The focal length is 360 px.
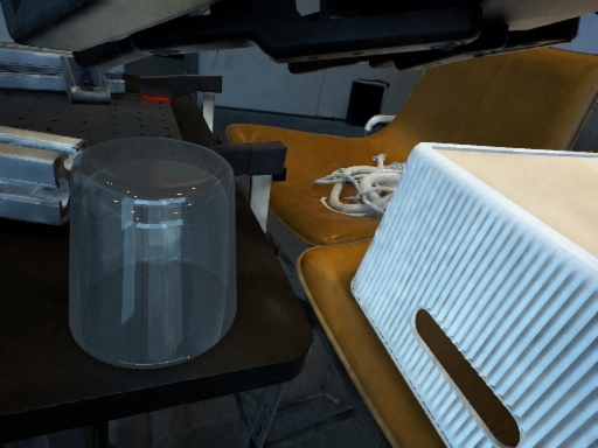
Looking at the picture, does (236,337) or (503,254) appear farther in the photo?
(503,254)

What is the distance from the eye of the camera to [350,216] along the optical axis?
1.648 ft

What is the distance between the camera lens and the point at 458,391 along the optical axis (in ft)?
0.793

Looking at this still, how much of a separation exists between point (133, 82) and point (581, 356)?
2.051 feet

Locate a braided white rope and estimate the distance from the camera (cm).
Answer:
(361, 210), 51.0 cm

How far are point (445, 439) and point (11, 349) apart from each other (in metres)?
0.260

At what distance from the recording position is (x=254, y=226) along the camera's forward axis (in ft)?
0.869

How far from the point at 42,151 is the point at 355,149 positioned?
2.278ft

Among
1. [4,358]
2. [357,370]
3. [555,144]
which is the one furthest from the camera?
[555,144]

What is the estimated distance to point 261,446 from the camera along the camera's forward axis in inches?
23.81

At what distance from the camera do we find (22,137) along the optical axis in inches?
8.12

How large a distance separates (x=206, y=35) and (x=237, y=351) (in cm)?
13.9

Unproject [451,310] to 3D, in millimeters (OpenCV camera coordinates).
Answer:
(103, 59, 244)

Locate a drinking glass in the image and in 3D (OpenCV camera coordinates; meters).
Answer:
(169,245), at (-0.046, 0.008, 0.130)

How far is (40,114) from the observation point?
1.155ft

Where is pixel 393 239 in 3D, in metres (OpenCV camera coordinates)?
(0.079, 0.013, 0.305)

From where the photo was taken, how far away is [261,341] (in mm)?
176

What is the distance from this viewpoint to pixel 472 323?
0.231m

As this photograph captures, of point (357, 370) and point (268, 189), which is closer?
point (268, 189)
